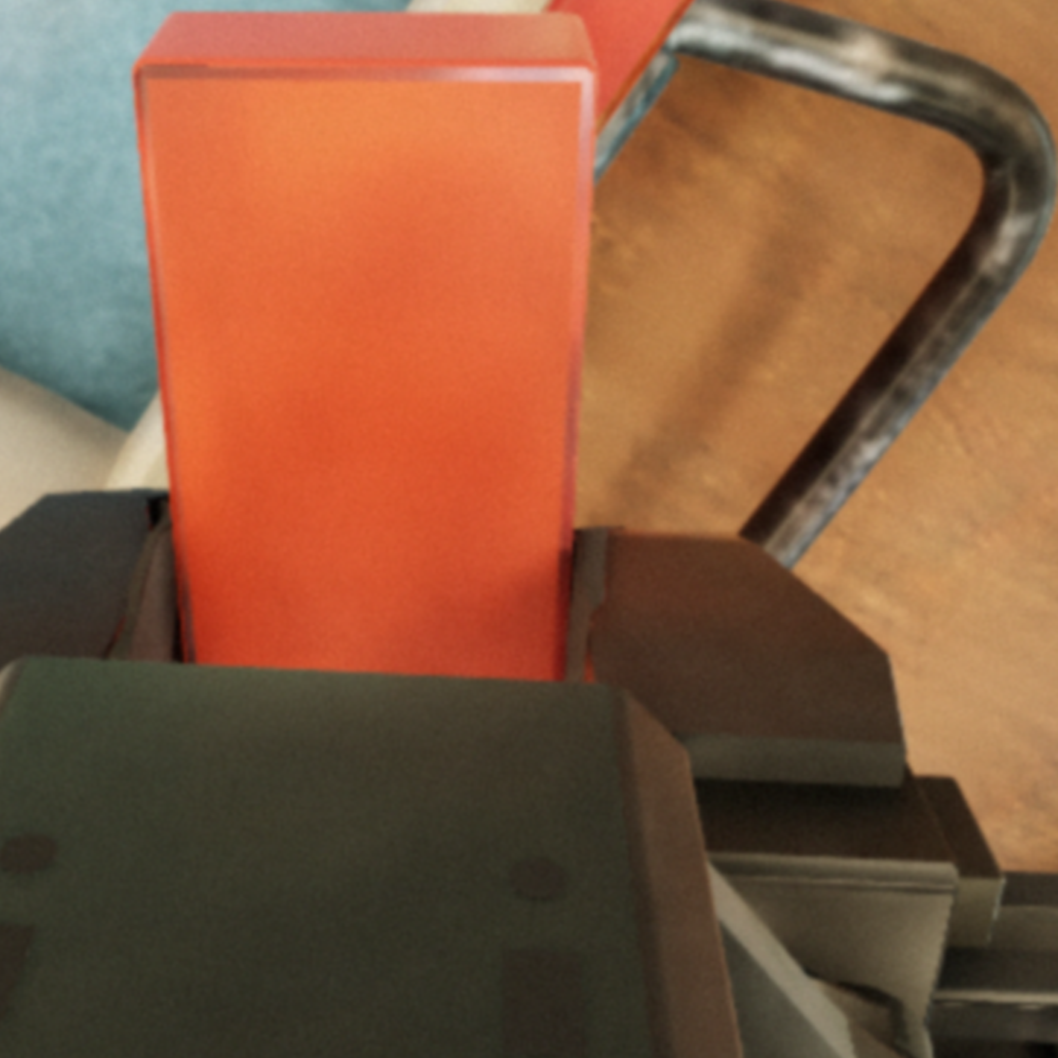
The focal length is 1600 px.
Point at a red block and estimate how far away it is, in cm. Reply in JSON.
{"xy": [314, 340], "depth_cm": 10.5}
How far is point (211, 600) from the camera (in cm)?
11.5
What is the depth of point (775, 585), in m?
0.105
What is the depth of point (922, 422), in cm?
23.5
